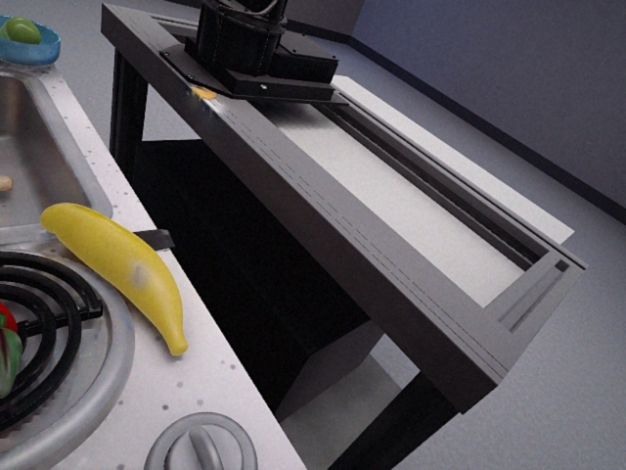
Okay, the point at [488, 245] versus the yellow banana near [162, 308]: which one's closer to the camera?
yellow banana near [162, 308]
How far does the point at [326, 331] lie from the point of view of this shot? Measure in cm. A rough figure will do. Leave out the unit.
47
What is the distance between the yellow banana near [162, 308] and the point at [45, 58], measured point to point? Measure in cm. A rough figure will do. Leave out the unit.
36
Which one is closer up, the point at [89, 248] or the point at [232, 461]?
point at [232, 461]
Please tell me the depth of the point at [45, 58] as seen from the camera. Measure in cm. A rough figure will do. Leave out the unit.
41
In this picture, how far from the camera is the point at [500, 393]? Measure in cm. A rough figure will do. Leave out the unit.
108
